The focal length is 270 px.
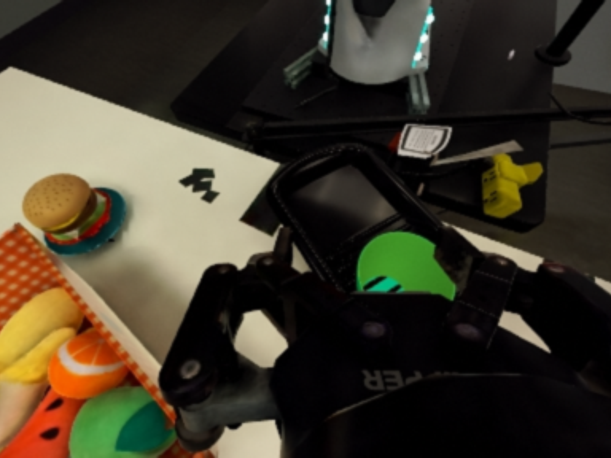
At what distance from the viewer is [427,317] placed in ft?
0.294

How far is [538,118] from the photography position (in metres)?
0.418

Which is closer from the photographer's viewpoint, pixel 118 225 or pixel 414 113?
pixel 118 225

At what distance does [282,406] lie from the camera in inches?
2.61

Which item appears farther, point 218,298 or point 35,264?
point 35,264

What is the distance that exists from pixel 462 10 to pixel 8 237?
81.9 cm

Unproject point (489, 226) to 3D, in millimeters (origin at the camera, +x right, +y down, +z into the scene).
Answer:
(795, -9, 1187)

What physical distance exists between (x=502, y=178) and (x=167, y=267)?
0.419m

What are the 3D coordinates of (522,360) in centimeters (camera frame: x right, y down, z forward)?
(5.9, 3.6, 7.5)

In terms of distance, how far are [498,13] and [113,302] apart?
875 mm

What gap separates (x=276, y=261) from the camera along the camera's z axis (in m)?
0.118

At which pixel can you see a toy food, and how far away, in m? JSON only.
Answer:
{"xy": [86, 207], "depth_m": 0.308}

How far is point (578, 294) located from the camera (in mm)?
95

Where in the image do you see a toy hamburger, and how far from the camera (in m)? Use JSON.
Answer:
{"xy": [58, 190], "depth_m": 0.288}

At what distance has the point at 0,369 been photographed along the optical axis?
212mm

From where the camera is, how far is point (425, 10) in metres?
0.365

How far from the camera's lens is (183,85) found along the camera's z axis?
1.728 metres

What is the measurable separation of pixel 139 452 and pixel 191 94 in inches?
20.22

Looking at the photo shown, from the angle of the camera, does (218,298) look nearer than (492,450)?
No
